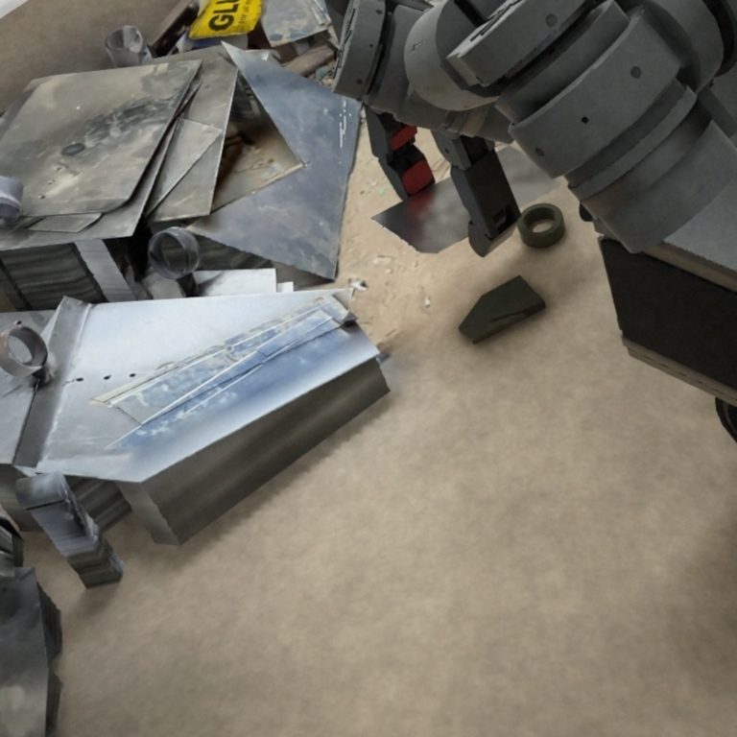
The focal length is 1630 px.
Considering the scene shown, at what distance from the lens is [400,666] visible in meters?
1.57

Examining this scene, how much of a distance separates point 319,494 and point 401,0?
2.135 feet

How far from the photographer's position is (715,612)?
4.980 ft

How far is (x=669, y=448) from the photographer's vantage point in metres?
1.65

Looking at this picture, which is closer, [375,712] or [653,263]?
[653,263]

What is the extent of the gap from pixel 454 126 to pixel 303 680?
0.63 metres

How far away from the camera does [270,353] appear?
176.5 centimetres

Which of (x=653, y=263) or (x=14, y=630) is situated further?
(x=14, y=630)

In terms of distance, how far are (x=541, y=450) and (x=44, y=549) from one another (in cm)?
55.6

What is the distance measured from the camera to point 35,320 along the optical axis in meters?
1.91

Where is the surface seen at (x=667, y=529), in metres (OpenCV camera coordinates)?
(0.291, 0.157, 1.589)

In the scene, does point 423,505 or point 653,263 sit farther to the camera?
point 423,505

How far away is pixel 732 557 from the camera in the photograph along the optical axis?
155.0 centimetres

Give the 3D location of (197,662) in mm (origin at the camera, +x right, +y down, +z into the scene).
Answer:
(-172, 296, 1641)

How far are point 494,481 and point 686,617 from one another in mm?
258

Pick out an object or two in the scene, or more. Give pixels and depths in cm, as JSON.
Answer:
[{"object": "olive-green five-sided block", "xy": [510, 311], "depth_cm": 180.7}, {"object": "large metal panel", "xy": [104, 358], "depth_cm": 181.5}]

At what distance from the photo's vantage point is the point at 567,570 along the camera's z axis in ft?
5.22

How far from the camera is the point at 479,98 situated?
3.336 ft
